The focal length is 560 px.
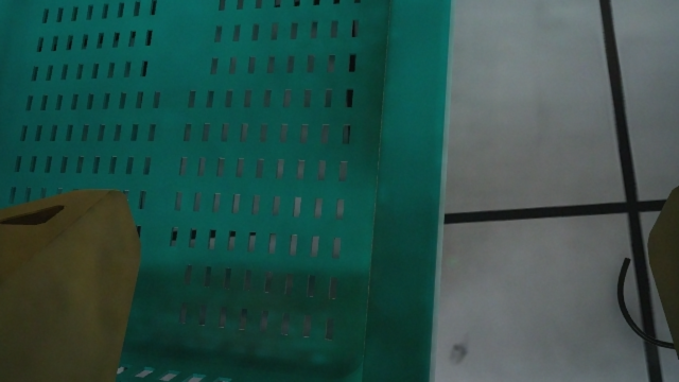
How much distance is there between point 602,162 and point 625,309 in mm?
52

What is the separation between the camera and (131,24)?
26.7 centimetres

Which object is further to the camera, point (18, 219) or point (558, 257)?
point (558, 257)

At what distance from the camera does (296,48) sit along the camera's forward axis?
0.787 ft

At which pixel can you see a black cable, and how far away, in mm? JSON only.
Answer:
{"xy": [624, 270], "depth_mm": 191}

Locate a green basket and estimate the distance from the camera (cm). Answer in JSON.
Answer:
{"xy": [410, 131], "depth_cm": 11.1}

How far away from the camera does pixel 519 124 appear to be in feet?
0.698

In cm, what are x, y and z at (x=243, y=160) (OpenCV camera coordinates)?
(-4.1, -1.3, 24.2)

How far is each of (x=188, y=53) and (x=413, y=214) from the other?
18.2cm

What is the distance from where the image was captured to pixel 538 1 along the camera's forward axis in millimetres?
221

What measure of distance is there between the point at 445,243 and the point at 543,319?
0.141 feet

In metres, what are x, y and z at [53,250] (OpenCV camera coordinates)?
(-0.031, 0.007, 0.062)

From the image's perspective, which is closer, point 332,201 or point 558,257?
point 558,257

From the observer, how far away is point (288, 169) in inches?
9.08

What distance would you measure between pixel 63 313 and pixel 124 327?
1.8cm

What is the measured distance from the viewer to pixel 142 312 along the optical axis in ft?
0.776

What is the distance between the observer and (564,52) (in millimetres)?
214

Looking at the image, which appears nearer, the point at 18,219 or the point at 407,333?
the point at 18,219

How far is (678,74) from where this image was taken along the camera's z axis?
0.659 ft
